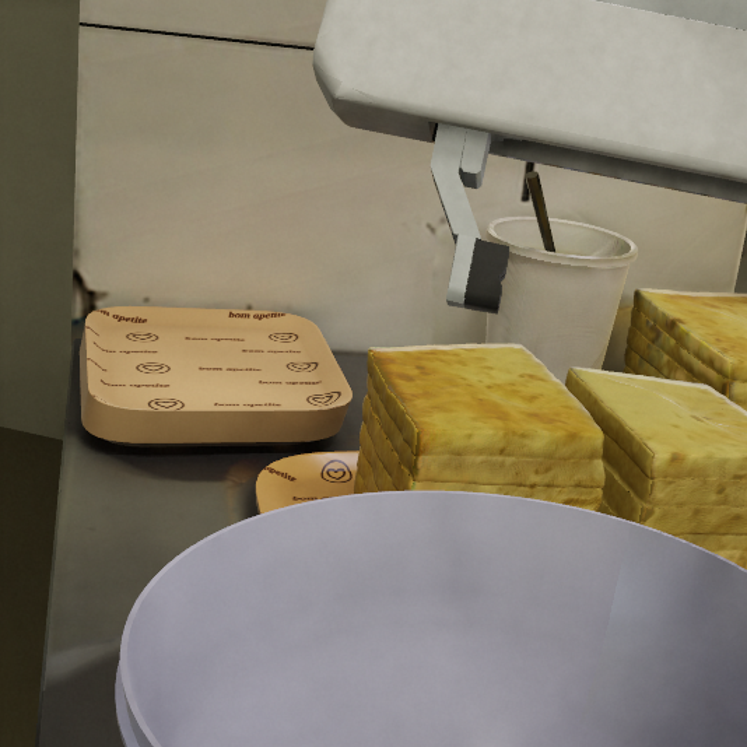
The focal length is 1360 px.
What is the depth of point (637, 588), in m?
0.58
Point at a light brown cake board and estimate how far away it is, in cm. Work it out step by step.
Pixel: (300, 379)
Endpoints: (80, 376), (343, 376)
Size in the image = 343 - 80 = 263 px
Physical size ≈ 17.9 cm
Depth = focal length * physical size / size in the image = 1360 * 17.9 / 263 = 92.6 cm
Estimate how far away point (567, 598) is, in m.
0.59
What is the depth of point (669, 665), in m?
0.57
